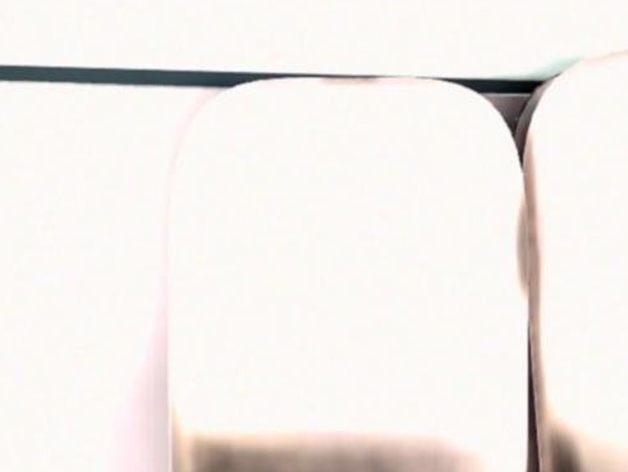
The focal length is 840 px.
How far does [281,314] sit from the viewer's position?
12.0 centimetres

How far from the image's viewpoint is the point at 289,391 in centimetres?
12.1

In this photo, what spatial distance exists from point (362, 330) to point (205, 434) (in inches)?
1.10

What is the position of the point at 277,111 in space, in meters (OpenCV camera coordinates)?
(-0.005, -0.018, 0.123)

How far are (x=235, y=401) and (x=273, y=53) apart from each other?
2.76 inches

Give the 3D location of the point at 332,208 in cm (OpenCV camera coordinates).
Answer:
(0.3, -0.4, 12.0)

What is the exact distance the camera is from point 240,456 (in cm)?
12.2

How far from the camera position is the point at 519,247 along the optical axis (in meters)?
0.127

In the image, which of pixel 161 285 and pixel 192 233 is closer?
pixel 192 233

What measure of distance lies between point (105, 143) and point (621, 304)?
0.316 ft

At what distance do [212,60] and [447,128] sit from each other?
2.23 inches

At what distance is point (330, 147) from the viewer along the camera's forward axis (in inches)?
4.75

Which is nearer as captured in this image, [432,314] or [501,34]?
[432,314]

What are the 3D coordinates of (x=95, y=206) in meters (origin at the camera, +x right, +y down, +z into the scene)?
(-0.042, -0.006, 0.160)

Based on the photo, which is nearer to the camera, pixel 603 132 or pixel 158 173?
pixel 603 132

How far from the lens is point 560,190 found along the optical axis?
0.414ft

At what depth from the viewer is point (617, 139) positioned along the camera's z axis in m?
0.123

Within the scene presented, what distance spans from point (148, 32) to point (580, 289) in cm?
9.2

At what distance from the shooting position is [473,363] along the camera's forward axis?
12.2 cm

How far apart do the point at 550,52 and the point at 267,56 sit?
5.4cm

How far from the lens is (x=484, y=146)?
0.124 meters
